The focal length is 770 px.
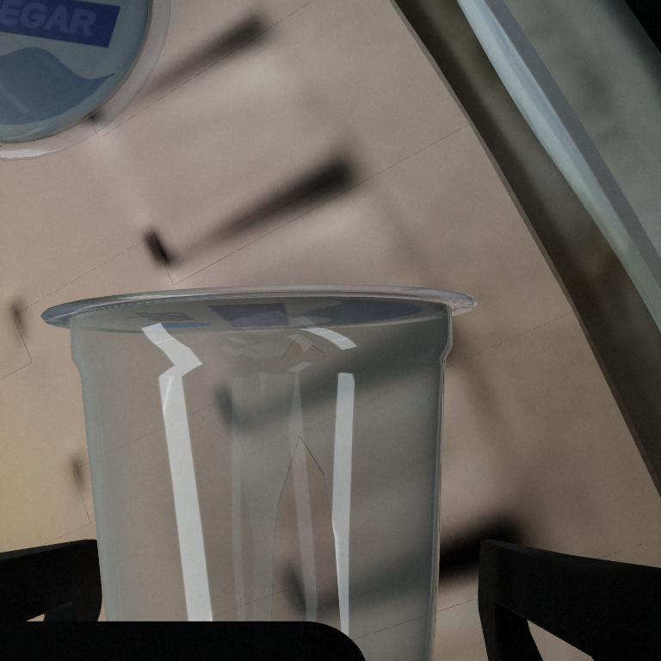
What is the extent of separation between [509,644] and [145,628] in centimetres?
8.3

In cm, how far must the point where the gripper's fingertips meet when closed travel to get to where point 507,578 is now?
4.4

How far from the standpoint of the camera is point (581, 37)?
0.121 metres

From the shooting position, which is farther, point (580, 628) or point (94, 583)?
point (94, 583)

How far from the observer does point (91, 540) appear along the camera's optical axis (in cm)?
14.6

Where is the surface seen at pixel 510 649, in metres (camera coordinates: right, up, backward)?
(0.031, -0.055, -0.132)

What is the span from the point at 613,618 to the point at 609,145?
0.231 ft

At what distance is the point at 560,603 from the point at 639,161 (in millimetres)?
65

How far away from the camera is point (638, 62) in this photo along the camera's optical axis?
0.118 meters

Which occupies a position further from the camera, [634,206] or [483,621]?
[483,621]

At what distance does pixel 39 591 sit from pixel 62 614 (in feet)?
0.060

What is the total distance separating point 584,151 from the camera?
12.5 cm

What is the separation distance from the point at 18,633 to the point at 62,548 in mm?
62

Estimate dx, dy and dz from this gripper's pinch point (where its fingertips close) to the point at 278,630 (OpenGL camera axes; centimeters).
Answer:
(0.3, 2.0, 8.0)

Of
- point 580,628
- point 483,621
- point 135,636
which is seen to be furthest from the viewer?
point 483,621

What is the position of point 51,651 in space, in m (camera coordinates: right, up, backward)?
(-0.025, -0.029, -0.069)

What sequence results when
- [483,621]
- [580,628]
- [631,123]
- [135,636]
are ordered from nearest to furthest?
1. [135,636]
2. [580,628]
3. [631,123]
4. [483,621]

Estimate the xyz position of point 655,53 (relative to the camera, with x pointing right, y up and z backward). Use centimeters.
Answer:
(5.1, 4.3, -12.1)

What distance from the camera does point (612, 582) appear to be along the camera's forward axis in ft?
0.284

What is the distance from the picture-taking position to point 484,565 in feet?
0.474

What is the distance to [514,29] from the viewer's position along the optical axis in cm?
13.0

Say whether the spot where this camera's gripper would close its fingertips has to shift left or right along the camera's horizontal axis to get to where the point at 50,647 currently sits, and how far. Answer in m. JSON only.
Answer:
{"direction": "left", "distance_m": 0.017}

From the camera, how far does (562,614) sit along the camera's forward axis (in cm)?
10.2

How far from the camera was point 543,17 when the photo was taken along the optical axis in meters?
0.124

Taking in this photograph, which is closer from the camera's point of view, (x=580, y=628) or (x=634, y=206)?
(x=580, y=628)
